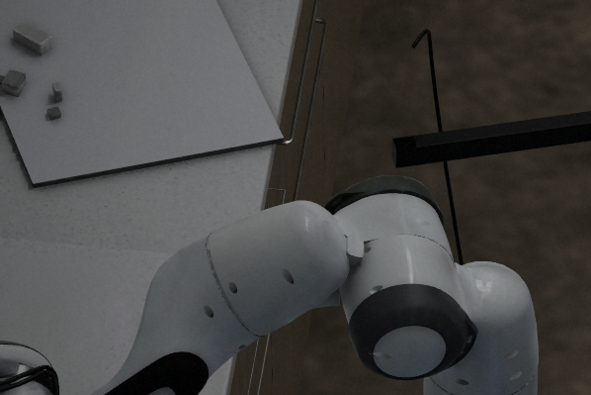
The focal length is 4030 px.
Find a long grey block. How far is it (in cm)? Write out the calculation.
Pixel: (21, 34)
Opposite edges: (13, 28), (51, 48)
Size in pixels = √((51 − 13)² + (48 − 28)²) = 43 px
True size ≈ 5.1 cm
Depth = focal length × true size ÷ size in pixels = 4030 × 5.1 ÷ 43 = 478.0 cm
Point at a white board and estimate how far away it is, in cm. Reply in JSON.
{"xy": [146, 17], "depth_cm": 487.8}
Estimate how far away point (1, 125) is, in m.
4.74
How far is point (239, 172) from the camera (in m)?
4.71
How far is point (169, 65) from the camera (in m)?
4.82
